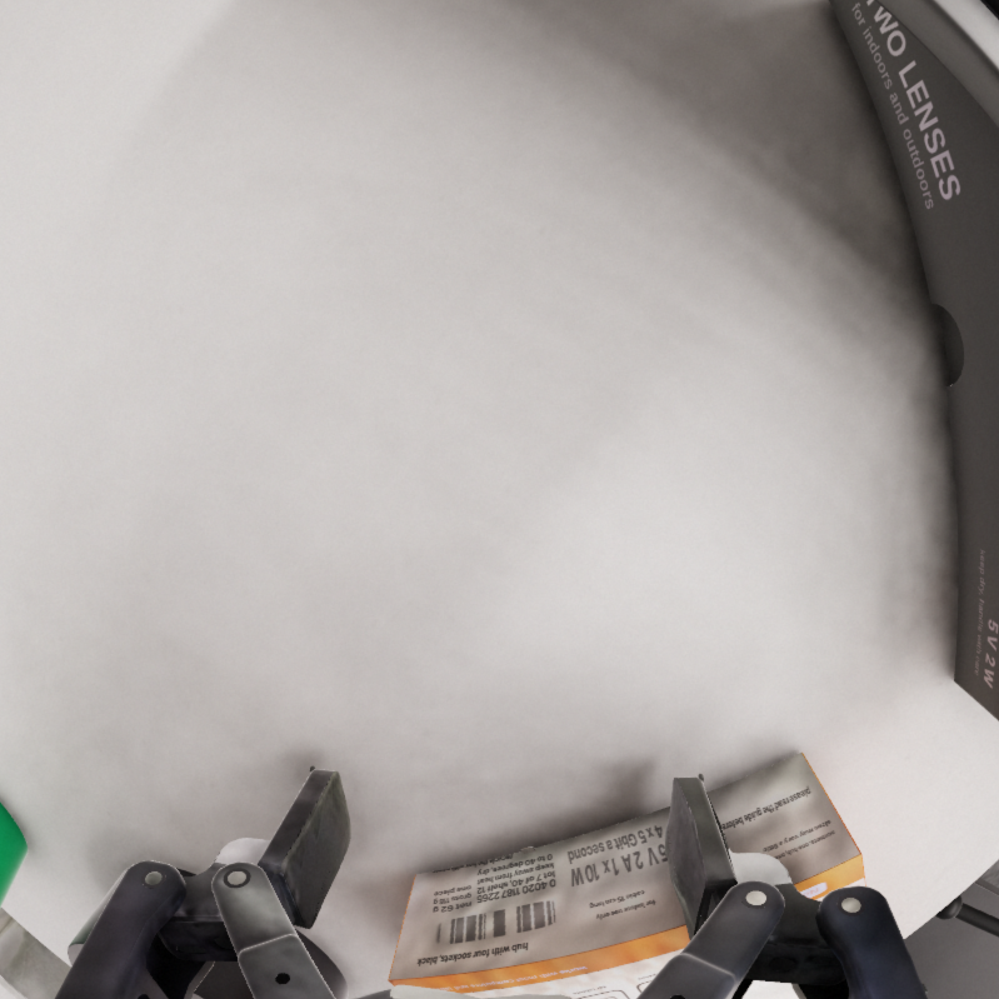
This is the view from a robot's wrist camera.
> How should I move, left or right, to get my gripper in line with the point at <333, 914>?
left
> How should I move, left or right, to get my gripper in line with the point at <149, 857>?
left
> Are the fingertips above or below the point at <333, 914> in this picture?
above
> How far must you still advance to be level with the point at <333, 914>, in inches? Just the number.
0.2
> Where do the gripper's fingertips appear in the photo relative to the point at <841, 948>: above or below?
above
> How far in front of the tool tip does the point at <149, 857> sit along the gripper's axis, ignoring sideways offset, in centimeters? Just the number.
0.6
